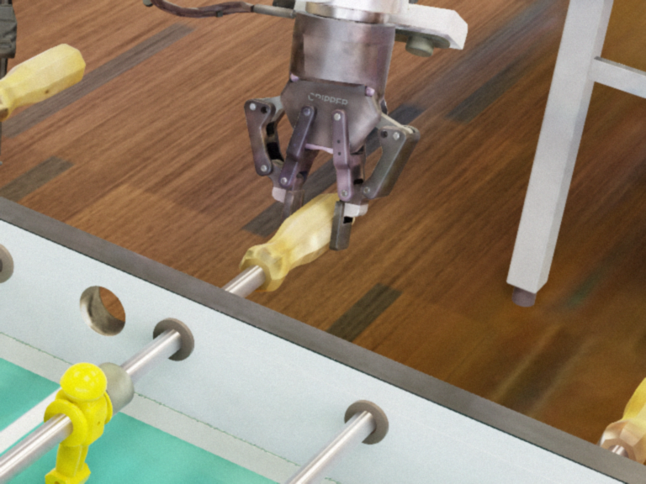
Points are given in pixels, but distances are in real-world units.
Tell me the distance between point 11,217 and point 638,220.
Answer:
Just about 2.15 m.
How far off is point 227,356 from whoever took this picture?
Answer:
I'd say 1.40 m.
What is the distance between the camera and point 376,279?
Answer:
It's about 3.16 m away.
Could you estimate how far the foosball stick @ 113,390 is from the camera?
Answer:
I'd estimate 1.32 m.
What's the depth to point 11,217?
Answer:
Somewhere near 1.45 m.
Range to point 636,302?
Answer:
About 3.22 m from the camera.
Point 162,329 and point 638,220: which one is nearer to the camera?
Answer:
I'd say point 162,329.
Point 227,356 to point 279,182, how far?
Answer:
They're about 0.21 m apart.
